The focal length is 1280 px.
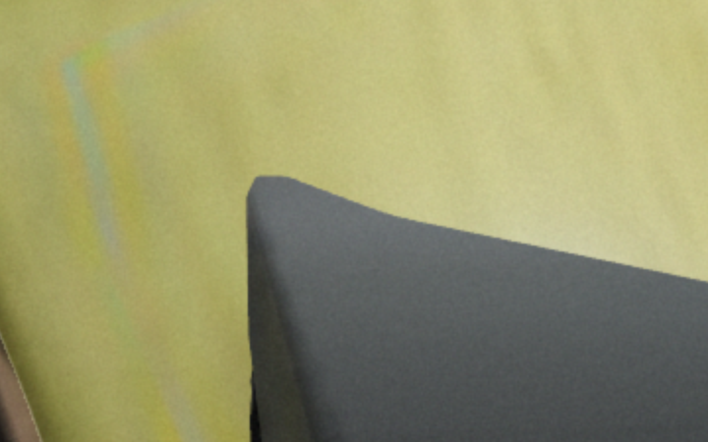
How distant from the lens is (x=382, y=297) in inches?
1.41

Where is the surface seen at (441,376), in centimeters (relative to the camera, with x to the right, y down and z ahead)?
(0.2, 0.3, 2.6)

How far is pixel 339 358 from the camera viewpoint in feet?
0.090

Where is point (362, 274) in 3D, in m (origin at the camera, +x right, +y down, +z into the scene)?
(0.000, 0.002, 0.041)

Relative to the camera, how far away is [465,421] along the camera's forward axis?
0.022 meters

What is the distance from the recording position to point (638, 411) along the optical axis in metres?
0.023

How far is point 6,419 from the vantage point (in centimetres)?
13.4

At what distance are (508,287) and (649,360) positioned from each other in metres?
0.011

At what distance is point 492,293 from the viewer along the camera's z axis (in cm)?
3.7

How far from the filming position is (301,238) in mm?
51

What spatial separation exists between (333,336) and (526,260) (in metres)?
0.016

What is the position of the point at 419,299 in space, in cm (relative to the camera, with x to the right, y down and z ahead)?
(0.2, 0.2, 3.6)

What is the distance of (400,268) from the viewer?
0.138 ft

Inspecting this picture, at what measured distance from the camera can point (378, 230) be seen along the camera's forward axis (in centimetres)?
5.4
